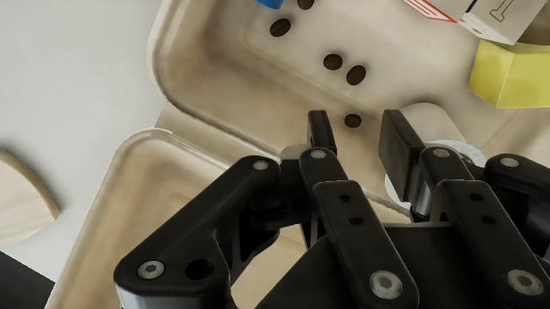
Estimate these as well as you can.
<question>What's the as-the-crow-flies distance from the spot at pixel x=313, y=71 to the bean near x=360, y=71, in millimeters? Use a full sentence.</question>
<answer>In the real scene, the spot at pixel x=313, y=71 and the bean near x=360, y=71 are separated by 26mm, point to point.</answer>
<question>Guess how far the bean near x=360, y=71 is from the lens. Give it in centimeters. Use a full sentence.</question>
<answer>The bean near x=360, y=71 sits 22.2cm from the camera.</answer>
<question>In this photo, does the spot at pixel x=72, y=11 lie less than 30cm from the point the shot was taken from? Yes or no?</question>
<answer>yes</answer>
